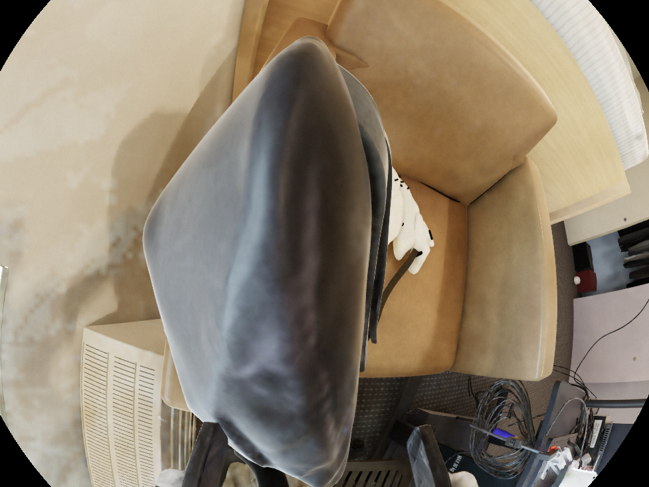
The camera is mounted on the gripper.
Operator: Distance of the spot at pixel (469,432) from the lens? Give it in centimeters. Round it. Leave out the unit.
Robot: 76
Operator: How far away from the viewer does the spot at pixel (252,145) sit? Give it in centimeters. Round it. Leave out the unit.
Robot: 6
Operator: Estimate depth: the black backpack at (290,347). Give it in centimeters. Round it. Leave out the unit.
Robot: 8
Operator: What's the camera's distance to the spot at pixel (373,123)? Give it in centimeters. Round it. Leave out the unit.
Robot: 12
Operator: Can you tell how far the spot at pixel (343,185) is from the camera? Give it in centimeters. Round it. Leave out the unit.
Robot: 9
